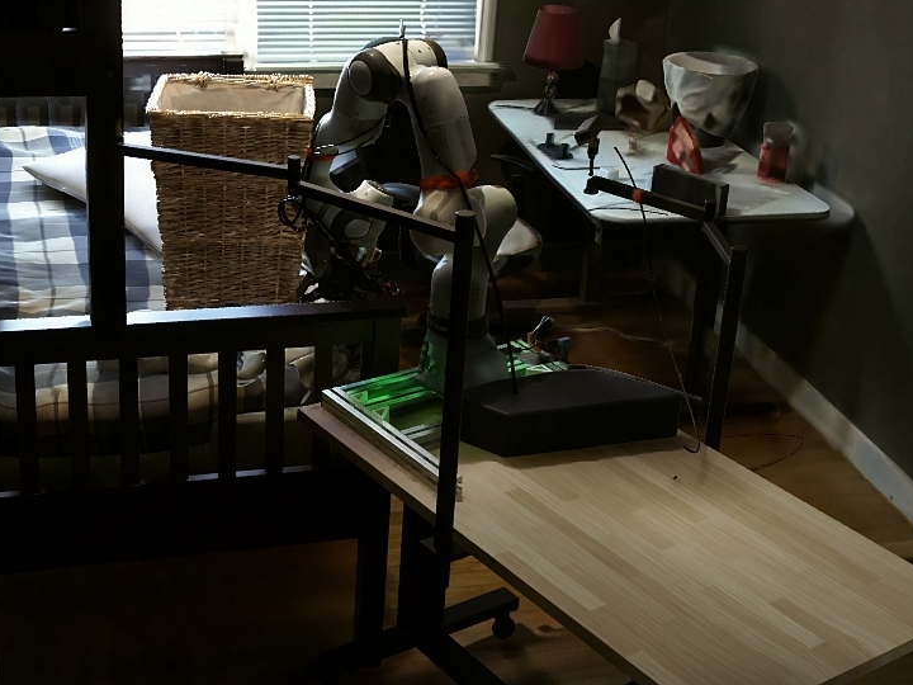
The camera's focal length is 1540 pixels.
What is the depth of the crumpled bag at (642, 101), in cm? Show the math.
Actual size ≈ 16.9 cm
Edges: (642, 79), (642, 130)
Apparent size = 130 − 79 = 51 px
Depth = focal length × actual size / apparent size = 1540 × 16.9 / 51 = 510.3 cm
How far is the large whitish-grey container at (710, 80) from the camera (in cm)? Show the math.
Actual size ≈ 24.4 cm
Edges: (670, 100), (749, 100)
Apparent size = 749 − 670 = 79 px
Depth = focal length × actual size / apparent size = 1540 × 24.4 / 79 = 475.6 cm
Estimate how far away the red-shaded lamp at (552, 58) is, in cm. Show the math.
Actual size ≈ 36.1 cm
Edges: (552, 5), (552, 114)
Apparent size = 114 − 5 = 109 px
Depth = focal length × actual size / apparent size = 1540 × 36.1 / 109 = 510.0 cm
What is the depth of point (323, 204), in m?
3.253
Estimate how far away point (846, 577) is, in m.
2.597
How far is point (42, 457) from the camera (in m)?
3.134
